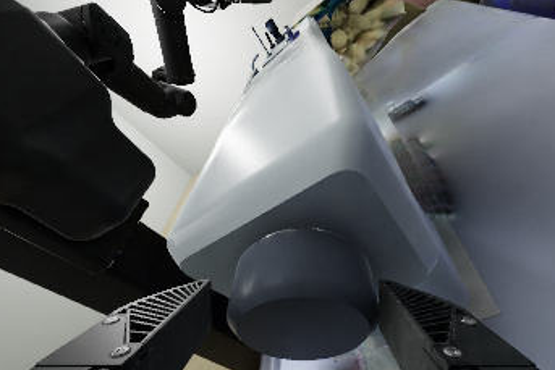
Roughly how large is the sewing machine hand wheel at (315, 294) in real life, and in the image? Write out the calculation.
Physical span ~ 6.6 cm
Edge pixels: (231, 294), (375, 294)
Span in pixels = 375 - 231 = 144 px
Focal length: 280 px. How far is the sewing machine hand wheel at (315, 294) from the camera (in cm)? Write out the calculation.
Distance = focal length * physical span / span in pixels = 280 * 6.6 / 144 = 12.8 cm
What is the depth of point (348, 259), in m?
0.13
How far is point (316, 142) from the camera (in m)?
0.13
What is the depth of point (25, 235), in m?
0.44
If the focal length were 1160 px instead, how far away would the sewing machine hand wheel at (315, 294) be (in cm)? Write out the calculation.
Distance = focal length * physical span / span in pixels = 1160 * 6.6 / 144 = 53.2 cm
